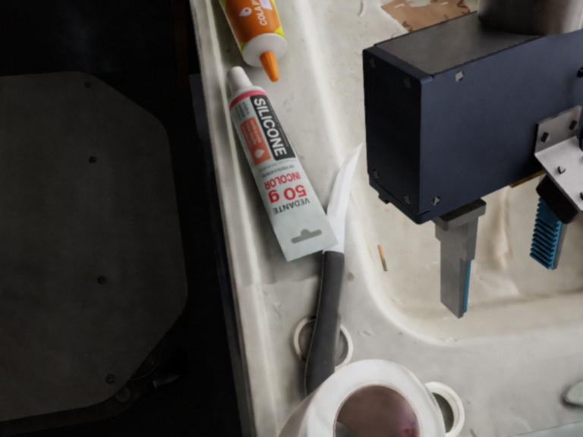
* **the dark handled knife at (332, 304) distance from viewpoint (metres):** 0.417
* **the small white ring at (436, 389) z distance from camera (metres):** 0.400
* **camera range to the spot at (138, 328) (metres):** 0.858
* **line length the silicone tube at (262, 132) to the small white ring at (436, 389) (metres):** 0.212
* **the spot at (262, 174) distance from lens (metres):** 0.442
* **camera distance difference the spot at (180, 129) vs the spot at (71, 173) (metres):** 0.520
